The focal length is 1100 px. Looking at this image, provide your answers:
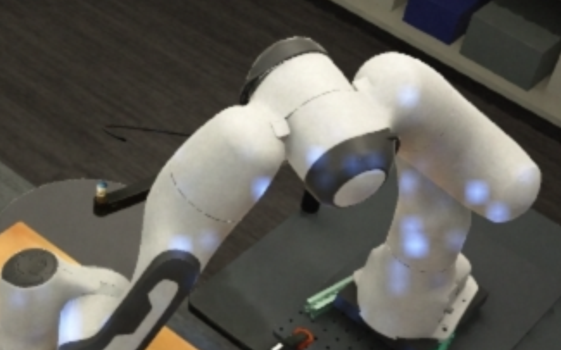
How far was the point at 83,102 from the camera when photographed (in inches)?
131.00

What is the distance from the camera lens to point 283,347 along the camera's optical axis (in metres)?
1.68

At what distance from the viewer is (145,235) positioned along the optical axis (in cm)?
129.5

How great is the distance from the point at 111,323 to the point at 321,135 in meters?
0.34

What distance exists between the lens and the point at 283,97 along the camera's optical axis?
1.27 meters

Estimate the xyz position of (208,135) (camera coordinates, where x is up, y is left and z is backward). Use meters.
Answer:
(0.045, 0.082, -1.248)

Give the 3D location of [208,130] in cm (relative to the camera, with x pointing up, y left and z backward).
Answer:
(5.1, 8.2, -125.3)

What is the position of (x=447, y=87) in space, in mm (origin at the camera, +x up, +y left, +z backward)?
(107, -205, -1367)

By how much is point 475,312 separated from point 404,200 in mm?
350

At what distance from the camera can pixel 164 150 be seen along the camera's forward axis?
127.02 inches

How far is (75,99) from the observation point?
333.2cm

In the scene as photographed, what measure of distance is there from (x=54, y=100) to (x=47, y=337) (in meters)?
1.98

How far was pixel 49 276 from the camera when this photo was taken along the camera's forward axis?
1.36 metres

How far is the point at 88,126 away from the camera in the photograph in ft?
10.65

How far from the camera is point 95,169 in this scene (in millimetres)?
3112

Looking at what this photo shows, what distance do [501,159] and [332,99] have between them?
317 millimetres

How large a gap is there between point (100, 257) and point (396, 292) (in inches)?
29.41

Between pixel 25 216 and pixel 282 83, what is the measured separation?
1.12m
